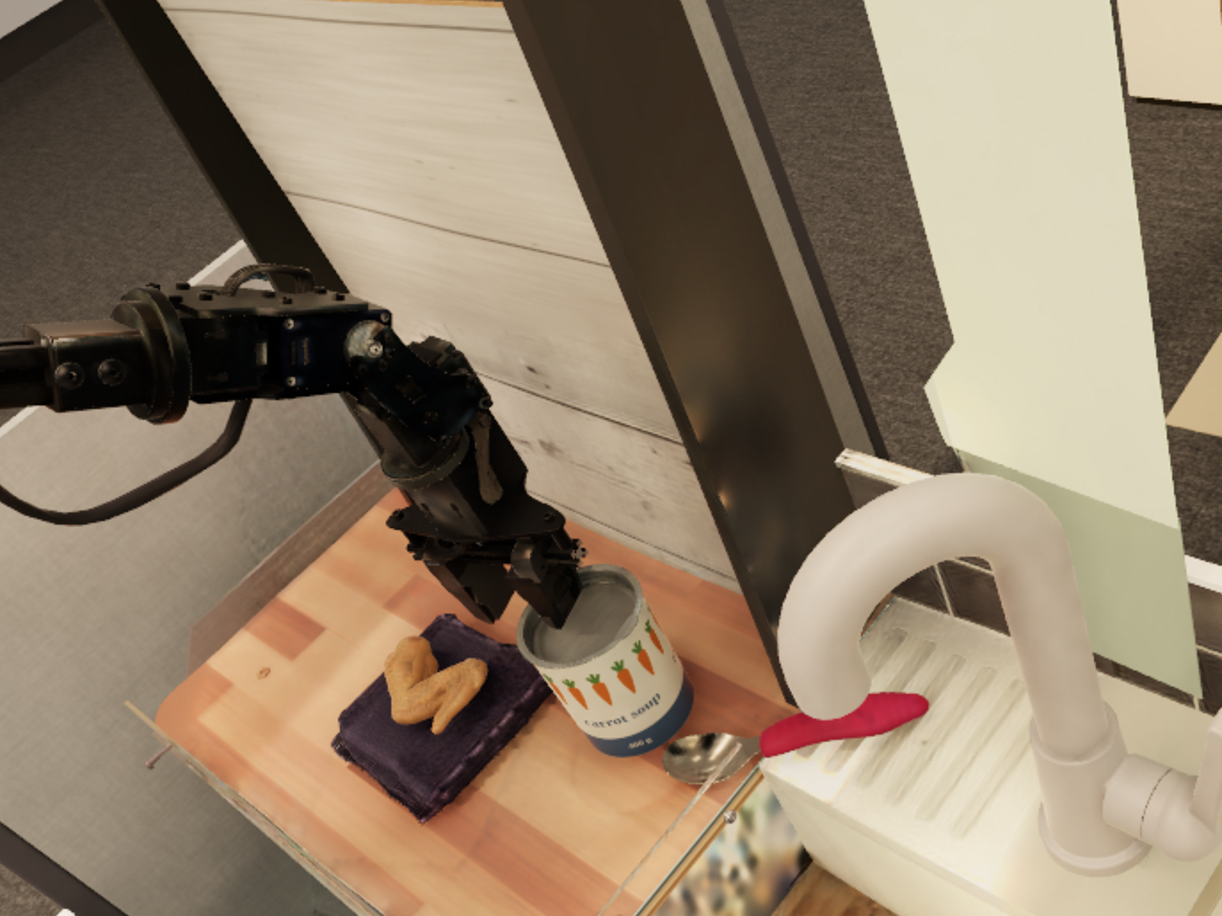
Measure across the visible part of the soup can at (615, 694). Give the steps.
Physical span ~ 6.1 cm
Edge pixels: (574, 721), (677, 654)
Apparent span = sqrt((677 - 574)**2 + (721 - 654)**2) = 123 px
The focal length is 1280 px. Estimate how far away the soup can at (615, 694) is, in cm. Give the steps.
Depth = focal length * physical span / apparent span = 1280 * 6.1 / 123 = 63.5 cm
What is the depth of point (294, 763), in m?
0.73
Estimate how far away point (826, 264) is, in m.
1.88
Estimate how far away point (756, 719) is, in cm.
64.4
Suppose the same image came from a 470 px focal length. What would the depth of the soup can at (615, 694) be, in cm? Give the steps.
Depth = focal length * physical span / apparent span = 470 * 6.1 / 123 = 23.3 cm
